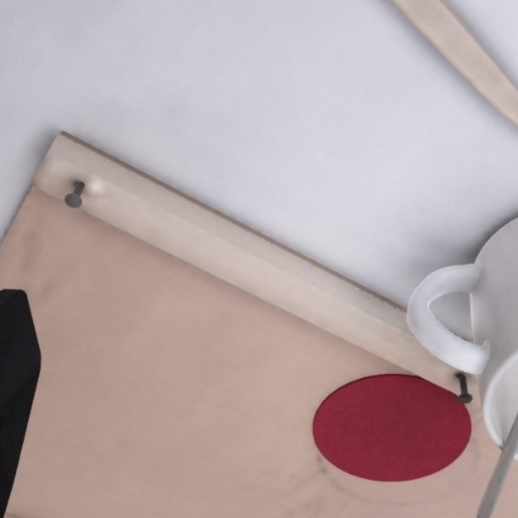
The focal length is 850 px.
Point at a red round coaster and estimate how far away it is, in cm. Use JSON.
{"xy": [419, 444], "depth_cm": 48.8}
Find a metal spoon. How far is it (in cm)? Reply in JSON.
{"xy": [501, 470], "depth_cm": 35.6}
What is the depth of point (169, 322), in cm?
43.8
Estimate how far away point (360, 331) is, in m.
0.420
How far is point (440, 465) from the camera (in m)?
0.498
